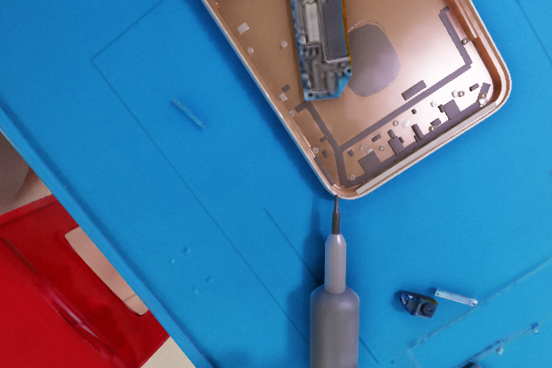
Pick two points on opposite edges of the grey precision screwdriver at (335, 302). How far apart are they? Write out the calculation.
True span ≈ 1.7 cm
Opposite edges: (310, 302), (359, 302)
Span in the image = 359 - 310 = 49 px
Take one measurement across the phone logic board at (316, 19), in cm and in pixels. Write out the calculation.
True span ≈ 1.8 cm
Opposite edges: (293, 21), (346, 18)
Span in the image = sqrt((346 - 293)^2 + (21 - 18)^2) = 53 px
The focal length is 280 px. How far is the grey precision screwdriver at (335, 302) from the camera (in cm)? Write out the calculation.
Depth = focal length * true span / span in the image = 280 * 1.7 / 49 = 9.7 cm
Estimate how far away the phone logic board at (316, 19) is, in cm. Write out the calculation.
Depth = focal length * true span / span in the image = 280 * 1.8 / 53 = 9.5 cm
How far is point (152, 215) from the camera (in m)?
0.110
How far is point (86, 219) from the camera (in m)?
0.107
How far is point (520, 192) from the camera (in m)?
0.110
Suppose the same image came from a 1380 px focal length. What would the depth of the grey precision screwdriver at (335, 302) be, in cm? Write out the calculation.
Depth = focal length * true span / span in the image = 1380 * 1.7 / 49 = 47.9 cm
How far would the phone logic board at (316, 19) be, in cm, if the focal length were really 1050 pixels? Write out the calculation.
Depth = focal length * true span / span in the image = 1050 * 1.8 / 53 = 35.7 cm
